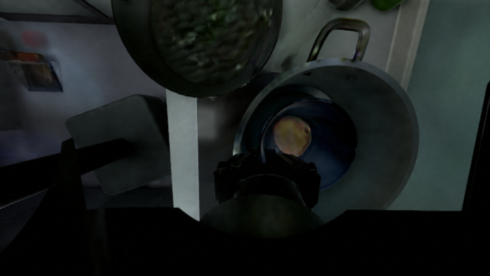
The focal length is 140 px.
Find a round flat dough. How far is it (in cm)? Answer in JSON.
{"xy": [292, 136], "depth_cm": 29.8}
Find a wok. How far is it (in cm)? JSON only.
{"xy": [129, 12], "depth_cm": 28.7}
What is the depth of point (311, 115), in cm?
30.5
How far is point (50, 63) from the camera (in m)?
1.030
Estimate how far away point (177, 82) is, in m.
0.327
